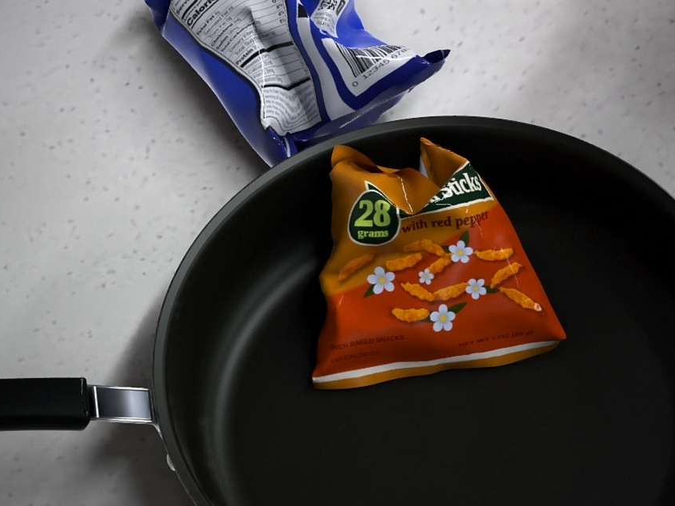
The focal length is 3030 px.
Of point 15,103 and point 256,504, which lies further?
point 15,103

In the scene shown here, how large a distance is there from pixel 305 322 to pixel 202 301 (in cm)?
5.8

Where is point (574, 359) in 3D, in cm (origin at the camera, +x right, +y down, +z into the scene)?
(11.5, 5.2, 147.0)

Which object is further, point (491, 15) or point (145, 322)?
point (491, 15)

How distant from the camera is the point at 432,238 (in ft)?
4.739

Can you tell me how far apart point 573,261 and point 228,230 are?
175 mm

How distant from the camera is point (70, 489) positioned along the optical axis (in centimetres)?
144.4

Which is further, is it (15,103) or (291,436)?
(15,103)

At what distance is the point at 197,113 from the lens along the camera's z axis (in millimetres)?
1566

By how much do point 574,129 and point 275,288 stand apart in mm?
181

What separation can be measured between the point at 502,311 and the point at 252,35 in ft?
0.651

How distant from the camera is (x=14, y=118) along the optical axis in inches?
61.75

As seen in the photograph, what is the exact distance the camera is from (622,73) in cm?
157.1

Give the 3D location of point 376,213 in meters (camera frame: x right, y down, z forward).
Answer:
(0.018, -0.019, 1.438)

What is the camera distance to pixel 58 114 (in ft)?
5.148

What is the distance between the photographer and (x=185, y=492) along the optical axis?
144.1 cm

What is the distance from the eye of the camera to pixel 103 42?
62.78 inches
